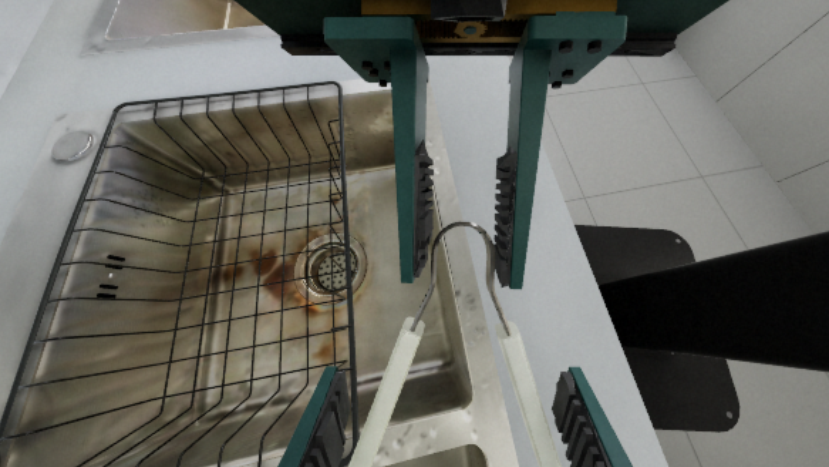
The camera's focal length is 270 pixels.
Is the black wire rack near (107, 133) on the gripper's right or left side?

left

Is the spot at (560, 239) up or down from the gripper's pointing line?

down

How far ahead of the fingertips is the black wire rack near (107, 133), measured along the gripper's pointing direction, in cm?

23.5

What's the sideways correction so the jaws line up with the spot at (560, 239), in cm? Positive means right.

11.1

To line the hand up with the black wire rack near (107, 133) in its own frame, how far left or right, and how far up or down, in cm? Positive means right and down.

-36.8, -5.7

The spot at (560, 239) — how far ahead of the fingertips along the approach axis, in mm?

166

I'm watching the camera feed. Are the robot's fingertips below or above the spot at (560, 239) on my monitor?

below

